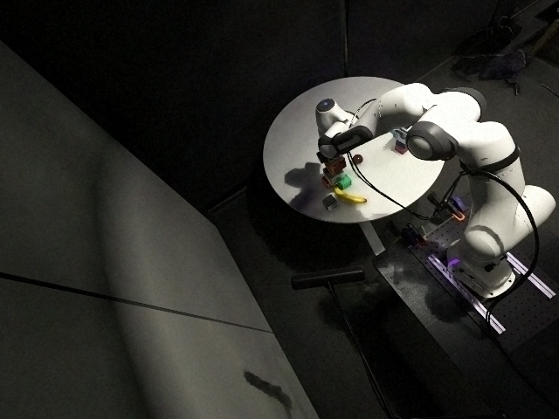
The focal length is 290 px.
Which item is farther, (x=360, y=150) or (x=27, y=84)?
(x=360, y=150)

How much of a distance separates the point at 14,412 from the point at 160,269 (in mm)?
649

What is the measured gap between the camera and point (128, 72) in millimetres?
1411

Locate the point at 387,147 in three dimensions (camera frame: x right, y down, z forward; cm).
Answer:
(58.1, -33.6, 157.2)

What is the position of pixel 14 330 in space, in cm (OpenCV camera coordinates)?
(-40.5, 18.5, 44.6)

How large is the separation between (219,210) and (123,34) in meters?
1.486

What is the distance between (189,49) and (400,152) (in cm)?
120.3

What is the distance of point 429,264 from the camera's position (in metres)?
1.135

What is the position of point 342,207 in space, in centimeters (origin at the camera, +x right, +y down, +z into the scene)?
(32.2, -1.1, 148.4)

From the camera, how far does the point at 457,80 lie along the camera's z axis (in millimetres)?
2544

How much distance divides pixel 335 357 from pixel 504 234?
4.715ft

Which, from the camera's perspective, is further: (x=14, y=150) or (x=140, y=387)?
(x=14, y=150)

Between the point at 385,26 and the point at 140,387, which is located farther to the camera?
the point at 385,26

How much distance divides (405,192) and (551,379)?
841mm

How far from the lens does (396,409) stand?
1.667 metres

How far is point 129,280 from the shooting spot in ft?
2.658

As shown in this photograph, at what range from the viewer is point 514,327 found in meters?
0.985

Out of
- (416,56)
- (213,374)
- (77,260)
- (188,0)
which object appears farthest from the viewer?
(416,56)

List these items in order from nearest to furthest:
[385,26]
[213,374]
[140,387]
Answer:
[140,387], [213,374], [385,26]

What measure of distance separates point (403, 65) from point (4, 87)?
98.35 inches

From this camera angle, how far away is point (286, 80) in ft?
6.258

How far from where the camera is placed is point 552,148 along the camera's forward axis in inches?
82.57

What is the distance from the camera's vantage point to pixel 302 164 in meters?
1.656
